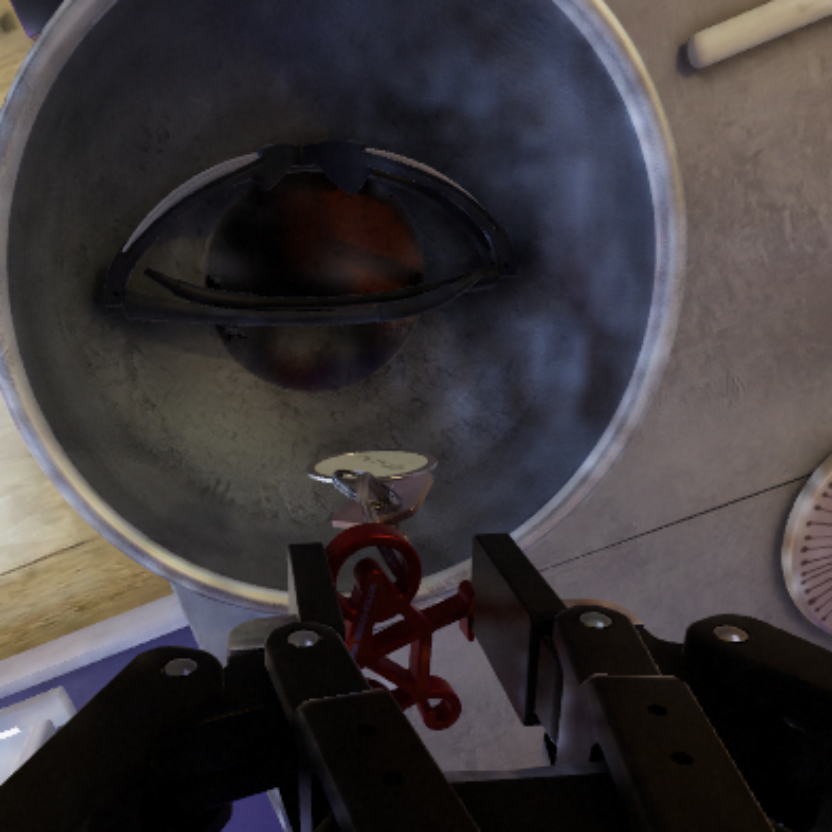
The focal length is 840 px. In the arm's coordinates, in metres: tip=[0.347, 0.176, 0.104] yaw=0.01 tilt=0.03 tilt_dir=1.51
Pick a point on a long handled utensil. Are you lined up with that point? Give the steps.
Long handled utensil: pixel (729, 41)
Where the gripper would land: (325, 417)
Gap right in the picture ≈ 0.137 m
Gap up in the picture ≈ 0.124 m
Picture right, in the arm's axes = (cos(yaw), sin(yaw)) = (cos(0.01), sin(0.01)) = (1.000, 0.010)
Picture up, in the arm's axes = (-sin(yaw), cos(yaw)) = (-0.010, 1.000)
Move = gap right · picture right + gap up · picture up = 0.137 · (1.000, 0.010) + 0.124 · (-0.010, 1.000) = (0.136, 0.125) m
Goal = tip + move = (0.347, 0.176) + (0.136, 0.125) = (0.483, 0.301) m
Length of the move = √(0.136² + 0.125²) = 0.185 m
Lined up (within 0.02 m)? 0.185 ≥ 0.02, so no
